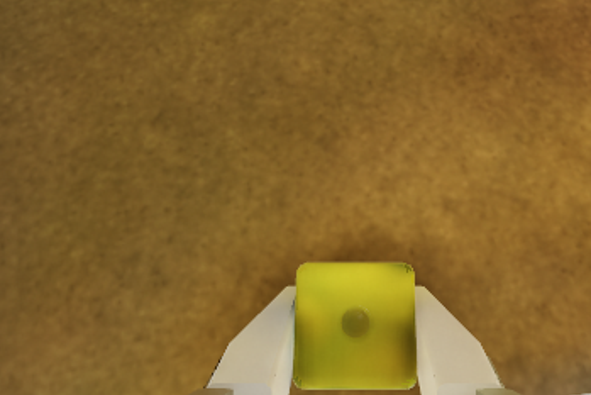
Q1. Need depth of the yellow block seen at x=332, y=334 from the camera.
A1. 15.3 centimeters.

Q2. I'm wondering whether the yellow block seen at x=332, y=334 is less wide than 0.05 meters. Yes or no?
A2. Yes.

